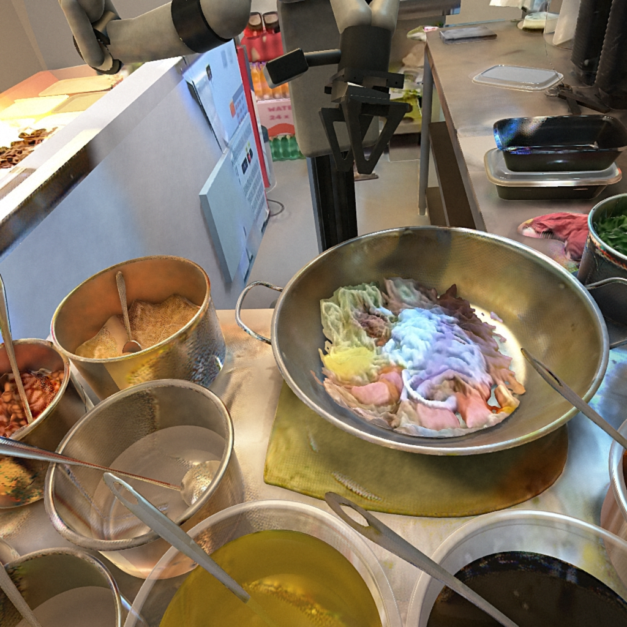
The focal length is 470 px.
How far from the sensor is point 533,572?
13.48 inches

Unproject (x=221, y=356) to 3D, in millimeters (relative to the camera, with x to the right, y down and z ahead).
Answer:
(-113, 53, 579)

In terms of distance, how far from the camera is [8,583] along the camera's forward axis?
33.3cm

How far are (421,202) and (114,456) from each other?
1.931 meters

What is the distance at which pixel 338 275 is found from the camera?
0.619m

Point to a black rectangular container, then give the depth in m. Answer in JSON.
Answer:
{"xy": [537, 139], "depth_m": 0.819}

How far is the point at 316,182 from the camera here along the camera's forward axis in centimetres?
114.6

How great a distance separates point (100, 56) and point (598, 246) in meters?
0.844

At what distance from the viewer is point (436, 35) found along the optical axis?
1642 mm

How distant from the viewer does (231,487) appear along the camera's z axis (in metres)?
0.409

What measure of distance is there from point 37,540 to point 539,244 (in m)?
0.731

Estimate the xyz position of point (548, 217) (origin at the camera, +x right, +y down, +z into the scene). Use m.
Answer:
(0.360, -0.147, 0.717)

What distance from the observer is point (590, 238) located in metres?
0.564

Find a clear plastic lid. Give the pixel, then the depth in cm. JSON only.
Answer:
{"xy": [525, 82], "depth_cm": 116.4}

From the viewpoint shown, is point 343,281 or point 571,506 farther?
point 343,281

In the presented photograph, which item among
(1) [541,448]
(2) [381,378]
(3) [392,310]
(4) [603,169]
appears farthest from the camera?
(4) [603,169]

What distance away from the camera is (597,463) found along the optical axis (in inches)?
17.48

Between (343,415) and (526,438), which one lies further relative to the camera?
(343,415)

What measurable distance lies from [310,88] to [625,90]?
2.163ft

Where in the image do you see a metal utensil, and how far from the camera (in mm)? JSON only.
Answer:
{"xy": [24, 449], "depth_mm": 385}
